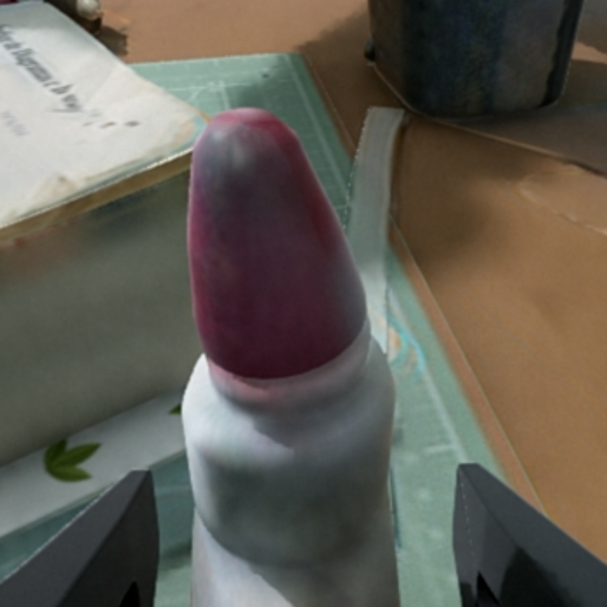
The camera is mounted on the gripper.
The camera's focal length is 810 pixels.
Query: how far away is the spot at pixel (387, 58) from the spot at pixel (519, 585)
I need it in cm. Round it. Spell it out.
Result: twenty-seven centimetres
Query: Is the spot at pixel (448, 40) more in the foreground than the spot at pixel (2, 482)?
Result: no
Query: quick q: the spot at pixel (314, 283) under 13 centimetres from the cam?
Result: yes
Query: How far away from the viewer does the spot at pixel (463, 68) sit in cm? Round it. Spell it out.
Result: twenty-nine centimetres
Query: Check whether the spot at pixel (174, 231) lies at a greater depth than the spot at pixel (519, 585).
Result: yes
